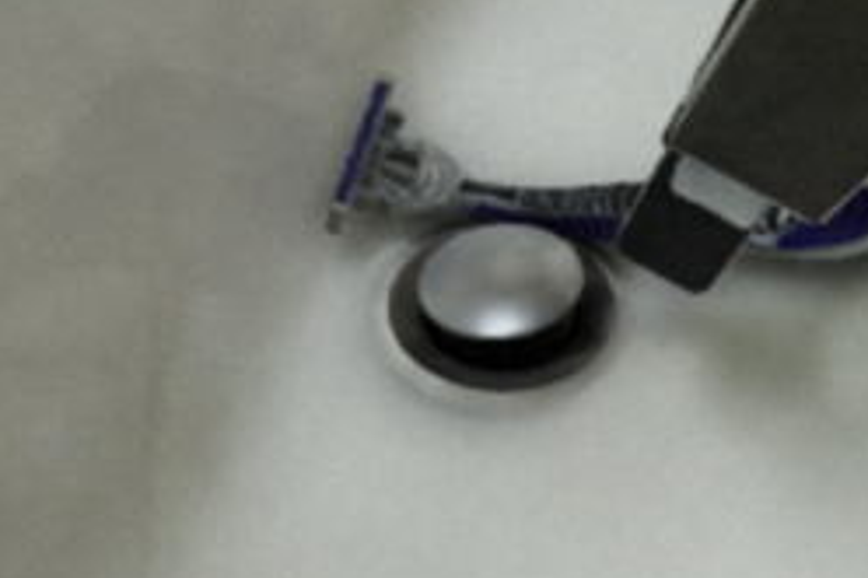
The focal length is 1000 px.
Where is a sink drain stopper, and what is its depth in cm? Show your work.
Location: (491, 285)
Endpoints: (420, 292), (580, 292)
Apparent size = 580 - 420 = 160 px
Real size ≈ 3.5 cm
Distance = focal length × real size / apparent size = 1000 × 3.5 / 160 = 21.9 cm
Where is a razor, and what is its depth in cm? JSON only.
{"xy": [561, 211], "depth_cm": 23.0}
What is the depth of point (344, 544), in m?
0.184
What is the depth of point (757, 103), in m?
0.135
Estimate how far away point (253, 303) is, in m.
0.224
